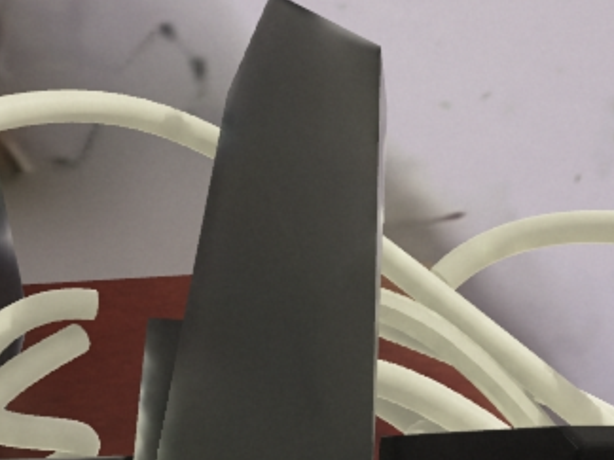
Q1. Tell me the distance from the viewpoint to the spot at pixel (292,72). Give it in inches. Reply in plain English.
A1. It's roughly 6.2in from the lens.

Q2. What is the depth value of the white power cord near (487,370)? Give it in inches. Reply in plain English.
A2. About 6.9in.

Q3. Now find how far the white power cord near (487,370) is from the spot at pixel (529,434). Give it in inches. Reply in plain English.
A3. I get 4.5in.

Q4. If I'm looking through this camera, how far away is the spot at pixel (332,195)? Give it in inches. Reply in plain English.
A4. Around 5.5in.

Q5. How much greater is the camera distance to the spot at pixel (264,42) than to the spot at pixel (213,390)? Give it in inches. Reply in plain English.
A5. 1.9in more distance.

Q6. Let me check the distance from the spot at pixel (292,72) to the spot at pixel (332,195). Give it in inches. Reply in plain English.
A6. It comes to 1.2in.

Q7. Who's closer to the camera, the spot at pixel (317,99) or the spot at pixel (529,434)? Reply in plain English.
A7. The spot at pixel (529,434), it seems.

